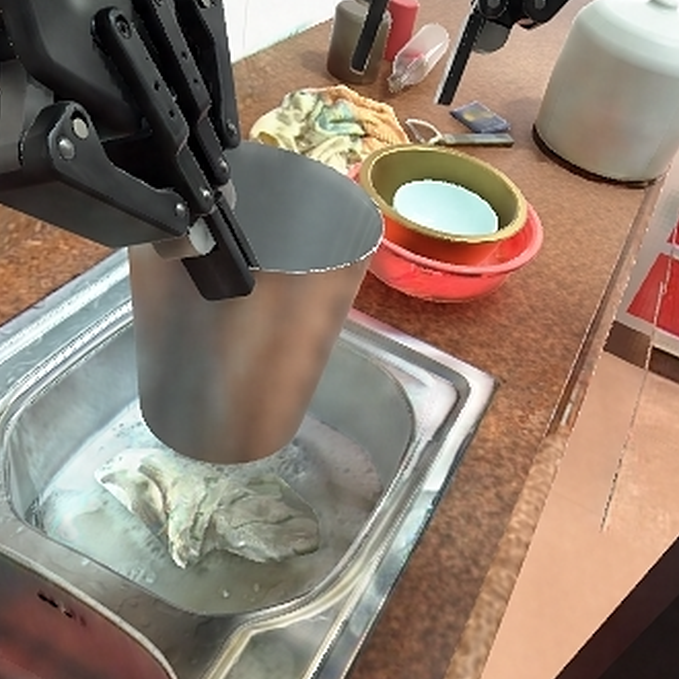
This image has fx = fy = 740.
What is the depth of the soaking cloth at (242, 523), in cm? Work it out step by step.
Real span ≈ 21.1 cm
Endpoints: (111, 492), (320, 543)
Span in pixels = √((320 - 111)² + (543 - 492)²) = 215 px
Depth = focal length · real span / span in pixels = 740 · 21.1 / 215 = 72.6 cm
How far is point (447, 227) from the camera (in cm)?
90.7
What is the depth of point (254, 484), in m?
0.763
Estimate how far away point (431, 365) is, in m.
0.756
